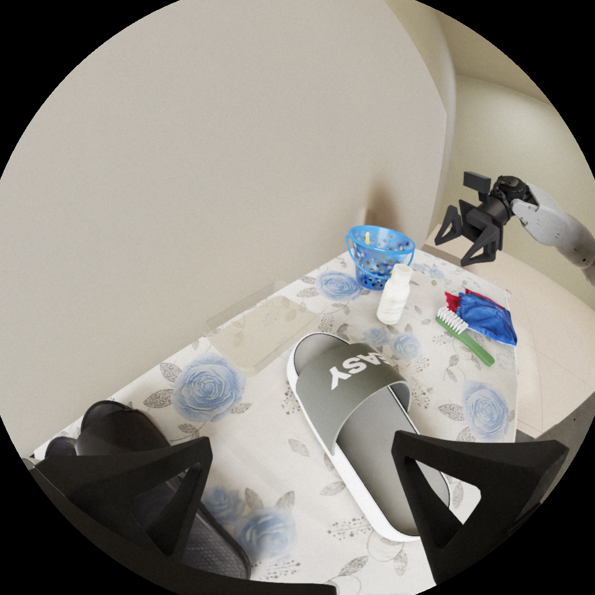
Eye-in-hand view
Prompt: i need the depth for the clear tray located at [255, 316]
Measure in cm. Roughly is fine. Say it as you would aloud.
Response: Thirty-seven centimetres.

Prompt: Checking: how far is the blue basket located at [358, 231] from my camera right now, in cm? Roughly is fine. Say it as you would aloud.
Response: Forty-five centimetres.

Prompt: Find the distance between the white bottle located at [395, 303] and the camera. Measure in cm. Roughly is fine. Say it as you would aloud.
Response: Thirty-three centimetres.

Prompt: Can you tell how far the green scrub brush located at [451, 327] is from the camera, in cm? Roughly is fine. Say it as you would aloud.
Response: Thirty-three centimetres.

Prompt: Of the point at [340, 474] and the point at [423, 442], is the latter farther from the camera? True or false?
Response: False.

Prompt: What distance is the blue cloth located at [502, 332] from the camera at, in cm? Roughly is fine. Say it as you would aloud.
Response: Thirty centimetres.

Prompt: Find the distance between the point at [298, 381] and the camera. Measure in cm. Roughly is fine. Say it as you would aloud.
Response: Twenty-three centimetres.

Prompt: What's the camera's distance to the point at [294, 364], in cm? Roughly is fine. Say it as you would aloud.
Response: Twenty-six centimetres.

